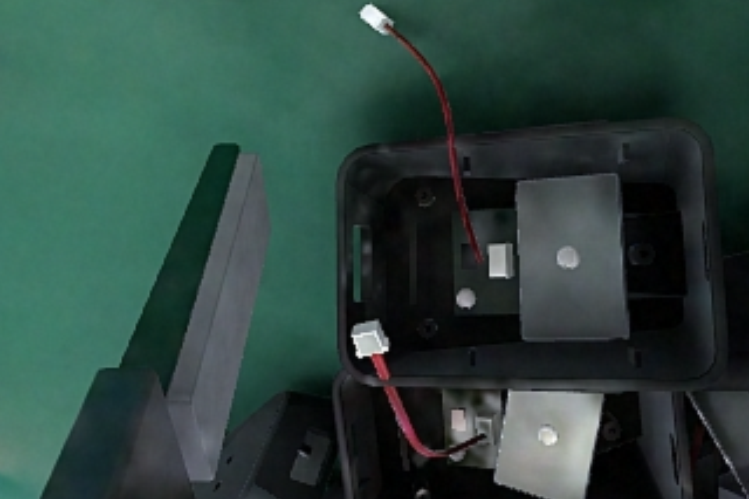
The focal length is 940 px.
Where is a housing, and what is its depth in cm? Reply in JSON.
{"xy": [506, 289], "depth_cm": 16.8}
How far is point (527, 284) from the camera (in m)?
0.165
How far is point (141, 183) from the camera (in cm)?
18.5
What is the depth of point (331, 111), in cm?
17.4
